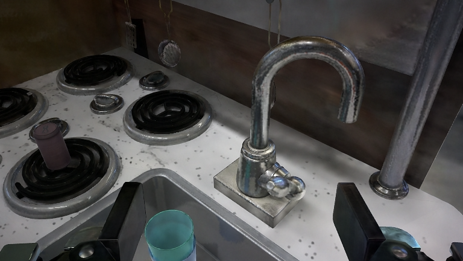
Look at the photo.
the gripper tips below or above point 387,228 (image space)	Above
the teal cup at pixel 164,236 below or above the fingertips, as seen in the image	Below
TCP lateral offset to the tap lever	Right: 3.9 centimetres
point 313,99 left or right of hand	Right
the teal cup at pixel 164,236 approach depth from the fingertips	14.8 centimetres
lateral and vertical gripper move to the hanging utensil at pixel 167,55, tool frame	Left: 10.2 centimetres and down: 4.7 centimetres
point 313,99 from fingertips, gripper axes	Right: 10.5 centimetres, down: 7.7 centimetres and forward: 29.3 centimetres
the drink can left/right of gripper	Left
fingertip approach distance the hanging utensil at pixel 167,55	39.7 centimetres
